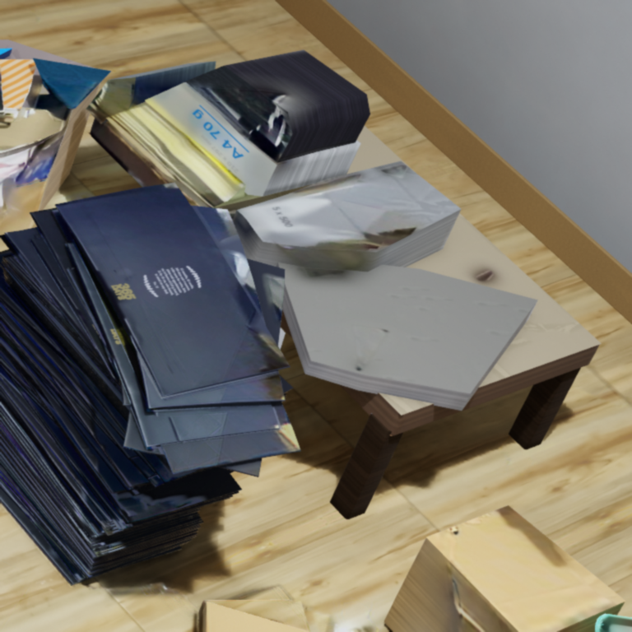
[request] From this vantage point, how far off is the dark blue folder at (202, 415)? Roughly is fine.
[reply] 11 feet
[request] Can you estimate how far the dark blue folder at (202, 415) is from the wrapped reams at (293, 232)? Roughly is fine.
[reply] 2 feet
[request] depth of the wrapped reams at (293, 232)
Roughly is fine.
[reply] 13 feet
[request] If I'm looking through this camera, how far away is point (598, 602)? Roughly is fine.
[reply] 12 feet
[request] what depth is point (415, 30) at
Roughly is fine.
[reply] 16 feet
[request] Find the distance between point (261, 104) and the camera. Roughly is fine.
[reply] 13 feet
